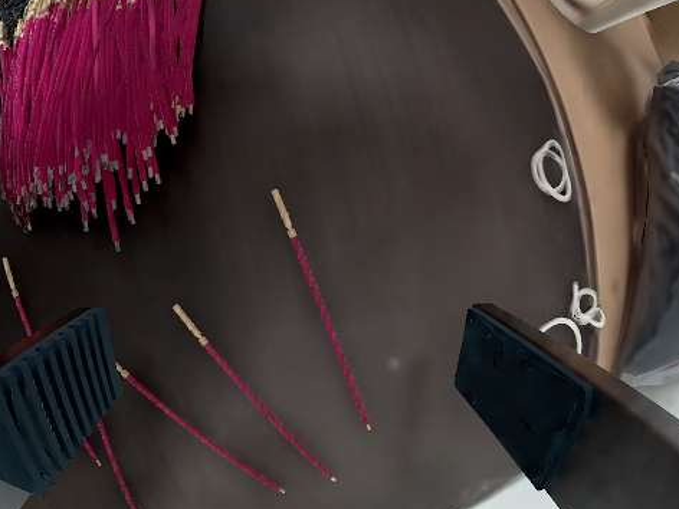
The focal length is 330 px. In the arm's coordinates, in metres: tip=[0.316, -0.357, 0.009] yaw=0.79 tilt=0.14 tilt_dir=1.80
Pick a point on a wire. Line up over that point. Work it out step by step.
Wire: pixel (153, 38)
Going straight down, the gripper lands at: (278, 323)
Error right in the image ≈ -0.040 m
Error up in the image ≈ 0.093 m
Image right, in the arm's axes = (cos(yaw), sin(yaw)) = (cos(0.79), sin(0.79)) = (0.704, 0.710)
Image up, in the arm's axes = (-sin(yaw), cos(yaw)) = (-0.710, 0.704)
Move = error right × image right + error up × image up = -0.040 × (0.704, 0.710) + 0.093 × (-0.710, 0.704) = (-0.094, 0.037) m
Target = tip + move = (0.316, -0.357) + (-0.094, 0.037) = (0.222, -0.320) m
Distance to move = √((-0.094)² + 0.037²) = 0.101 m
Lined up already (within 0.02 m)? 0.101 ≥ 0.02, so no
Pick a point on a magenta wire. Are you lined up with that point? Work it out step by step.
Magenta wire: pixel (275, 194)
Going straight down, the gripper lands at: (278, 323)
Error right in the image ≈ -0.001 m
Error up in the image ≈ 0.040 m
Image right, in the arm's axes = (cos(yaw), sin(yaw)) = (cos(0.79), sin(0.79)) = (0.704, 0.710)
Image up, in the arm's axes = (-sin(yaw), cos(yaw)) = (-0.710, 0.704)
Move = error right × image right + error up × image up = -0.001 × (0.704, 0.710) + 0.040 × (-0.710, 0.704) = (-0.029, 0.027) m
Target = tip + move = (0.316, -0.357) + (-0.029, 0.027) = (0.287, -0.330) m
Distance to move = √((-0.029)² + 0.027²) = 0.040 m
Lined up (within 0.02 m)? 0.040 ≥ 0.02, so no
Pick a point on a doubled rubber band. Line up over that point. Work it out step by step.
Doubled rubber band: pixel (545, 189)
Going straight down, the gripper lands at: (278, 323)
Error right in the image ≈ 0.111 m
Error up in the image ≈ 0.051 m
Image right, in the arm's axes = (cos(yaw), sin(yaw)) = (cos(0.79), sin(0.79)) = (0.704, 0.710)
Image up, in the arm's axes = (-sin(yaw), cos(yaw)) = (-0.710, 0.704)
Move = error right × image right + error up × image up = 0.111 × (0.704, 0.710) + 0.051 × (-0.710, 0.704) = (0.042, 0.115) m
Target = tip + move = (0.316, -0.357) + (0.042, 0.115) = (0.358, -0.242) m
Distance to move = √(0.042² + 0.115²) = 0.122 m
Lined up already (within 0.02 m)? 0.122 ≥ 0.02, so no
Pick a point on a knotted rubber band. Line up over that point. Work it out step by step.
Knotted rubber band: pixel (587, 317)
Going straight down, the gripper lands at: (278, 323)
Error right in the image ≈ 0.146 m
Error up in the image ≈ -0.005 m
Image right, in the arm's axes = (cos(yaw), sin(yaw)) = (cos(0.79), sin(0.79)) = (0.704, 0.710)
Image up, in the arm's axes = (-sin(yaw), cos(yaw)) = (-0.710, 0.704)
Move = error right × image right + error up × image up = 0.146 × (0.704, 0.710) + (-0.005) × (-0.710, 0.704) = (0.106, 0.100) m
Target = tip + move = (0.316, -0.357) + (0.106, 0.100) = (0.422, -0.257) m
Distance to move = √(0.106² + 0.100²) = 0.146 m
Lined up already (within 0.02 m)? 0.146 ≥ 0.02, so no
